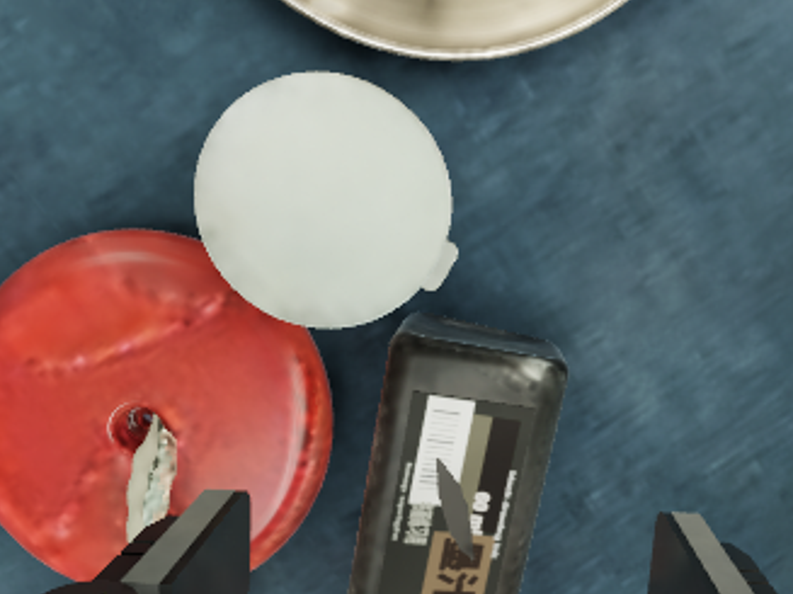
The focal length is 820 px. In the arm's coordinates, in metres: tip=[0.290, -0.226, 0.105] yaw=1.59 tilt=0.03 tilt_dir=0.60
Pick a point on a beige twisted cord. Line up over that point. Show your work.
Beige twisted cord: at (139, 486)
Where the gripper would land: (457, 450)
Gap right in the picture ≈ -0.077 m
Gap up in the picture ≈ -0.016 m
Picture right, in the arm's axes = (cos(yaw), sin(yaw)) = (cos(1.59), sin(1.59)) = (-0.019, 1.000)
Picture up, in the arm's axes = (-sin(yaw), cos(yaw)) = (-1.000, -0.019)
Move = gap right · picture right + gap up · picture up = -0.077 · (-0.019, 1.000) + (-0.016) · (-1.000, -0.019) = (0.017, -0.077) m
Goal = tip + move = (0.290, -0.226) + (0.017, -0.077) = (0.307, -0.303) m
Distance to move = √(0.017² + (-0.077)²) = 0.079 m
Already lined up (within 0.02 m)? 0.079 ≥ 0.02, so no
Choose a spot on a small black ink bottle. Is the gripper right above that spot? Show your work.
Small black ink bottle: at (481, 444)
Where the gripper would land: (457, 450)
Gap right in the picture ≈ 0.005 m
Gap up in the picture ≈ 0.002 m
Picture right, in the arm's axes = (cos(yaw), sin(yaw)) = (cos(1.59), sin(1.59)) = (-0.019, 1.000)
Picture up, in the arm's axes = (-sin(yaw), cos(yaw)) = (-1.000, -0.019)
Move = gap right · picture right + gap up · picture up = 0.005 · (-0.019, 1.000) + 0.002 · (-1.000, -0.019) = (-0.002, 0.005) m
Goal = tip + move = (0.290, -0.226) + (-0.002, 0.005) = (0.288, -0.221) m
Distance to move = √((-0.002)² + 0.005²) = 0.005 m
Lined up (within 0.02 m)? 0.005 < 0.02, so yes
